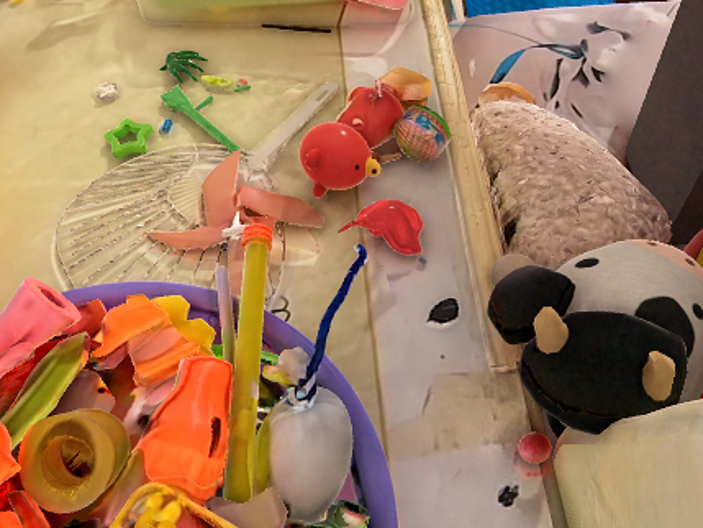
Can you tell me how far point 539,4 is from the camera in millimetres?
1172

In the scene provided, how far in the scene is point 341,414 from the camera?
0.392m

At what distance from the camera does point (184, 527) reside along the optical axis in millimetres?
338

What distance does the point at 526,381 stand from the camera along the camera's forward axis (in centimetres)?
39.9

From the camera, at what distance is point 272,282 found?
0.591 m

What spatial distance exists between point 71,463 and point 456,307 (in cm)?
31.3

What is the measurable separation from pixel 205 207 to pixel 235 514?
34.5cm

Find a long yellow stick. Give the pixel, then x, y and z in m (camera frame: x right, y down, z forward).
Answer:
(243, 399), at (-0.062, 0.078, 0.395)

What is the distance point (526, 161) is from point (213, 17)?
40.2 centimetres

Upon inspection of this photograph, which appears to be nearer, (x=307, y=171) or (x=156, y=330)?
(x=156, y=330)

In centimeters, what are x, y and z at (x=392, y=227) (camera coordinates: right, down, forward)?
(3.6, -3.2, 58.1)

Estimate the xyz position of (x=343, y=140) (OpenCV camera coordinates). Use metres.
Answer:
(-0.007, -0.110, 0.597)

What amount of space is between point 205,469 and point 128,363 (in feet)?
0.343

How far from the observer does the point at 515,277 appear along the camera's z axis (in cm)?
45.8

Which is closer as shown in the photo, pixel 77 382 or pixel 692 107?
pixel 77 382

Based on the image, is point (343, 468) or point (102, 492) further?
point (343, 468)

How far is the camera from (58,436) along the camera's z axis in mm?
352

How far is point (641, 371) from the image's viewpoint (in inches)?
14.67
